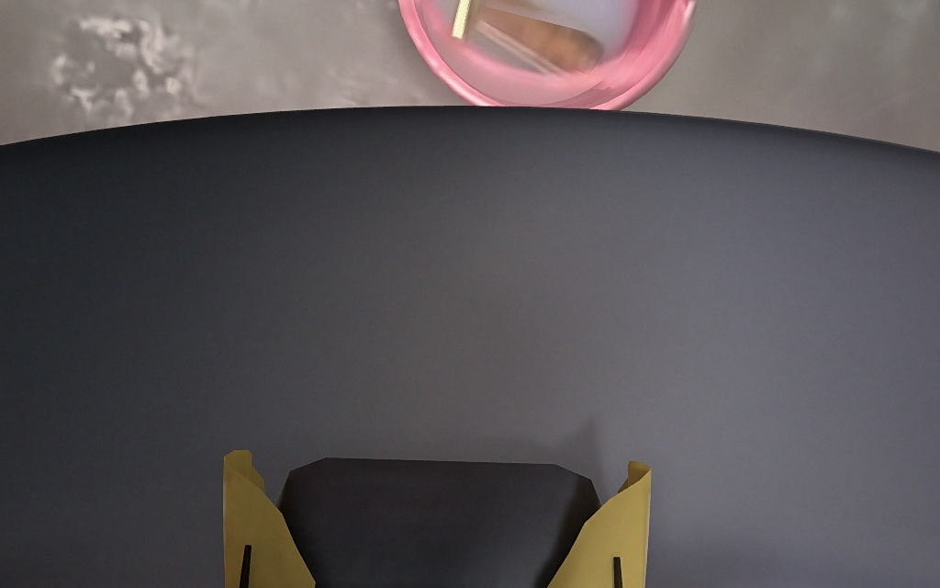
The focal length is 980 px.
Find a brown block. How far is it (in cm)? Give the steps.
Location: (576, 46)
Edges: (503, 11), (600, 59)
Size in the image = sqrt((600 - 503)**2 + (59 - 11)**2) = 108 px
Real size ~ 11.2 cm
Distance = focal length * real size / size in the image = 980 * 11.2 / 108 = 101.6 cm
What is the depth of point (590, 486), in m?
0.15
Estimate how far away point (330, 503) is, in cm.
14.7
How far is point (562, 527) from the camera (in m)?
0.14
